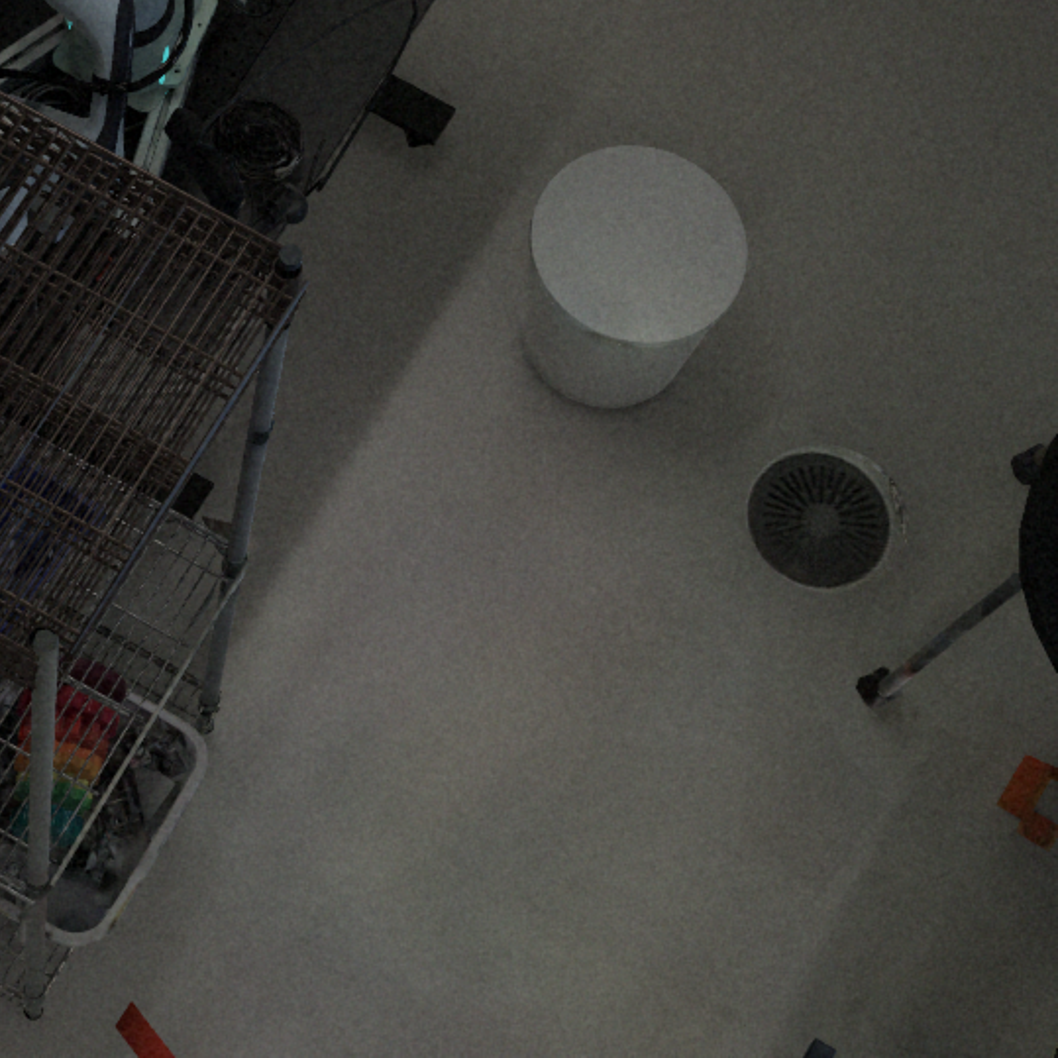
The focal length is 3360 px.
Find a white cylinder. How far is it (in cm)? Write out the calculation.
Location: (623, 252)
Endpoints: (537, 371), (700, 168)
Span in pixels = √((700 - 537)² + (371 - 168)²) = 260 px
Real span ≈ 42.4 cm
Distance = focal length × real span / span in pixels = 3360 × 42.4 / 260 = 547.9 cm
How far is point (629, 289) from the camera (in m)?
5.042
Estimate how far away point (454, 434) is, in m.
5.279
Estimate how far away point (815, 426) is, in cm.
535.6
